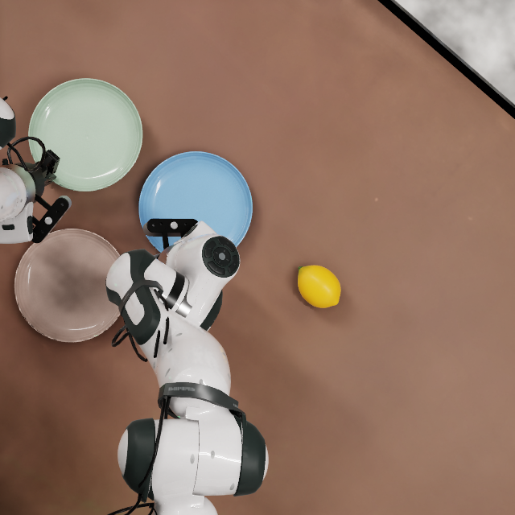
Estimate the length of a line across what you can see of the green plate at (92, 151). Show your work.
Actual span ≈ 19.9 cm
Edge pixels: (62, 83), (114, 183)
Span in the image = √((114 − 62)² + (183 − 83)²) = 113 px
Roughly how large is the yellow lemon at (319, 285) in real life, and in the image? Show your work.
Actual span ≈ 7.2 cm
Edge pixels: (319, 265), (319, 307)
Span in the image = 307 − 265 = 42 px
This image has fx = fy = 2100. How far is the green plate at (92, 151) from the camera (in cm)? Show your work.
Depth = focal length × actual span / span in the image = 2100 × 19.9 / 113 = 369.8 cm
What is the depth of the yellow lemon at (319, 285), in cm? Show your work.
Depth = focal length × actual span / span in the image = 2100 × 7.2 / 42 = 360.0 cm
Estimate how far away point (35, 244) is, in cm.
368.7
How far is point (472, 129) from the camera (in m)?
3.721
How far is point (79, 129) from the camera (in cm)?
369.2
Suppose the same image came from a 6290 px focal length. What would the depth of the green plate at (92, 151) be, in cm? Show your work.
Depth = focal length × actual span / span in the image = 6290 × 19.9 / 113 = 1107.7 cm
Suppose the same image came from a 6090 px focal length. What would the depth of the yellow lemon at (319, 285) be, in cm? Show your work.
Depth = focal length × actual span / span in the image = 6090 × 7.2 / 42 = 1044.0 cm
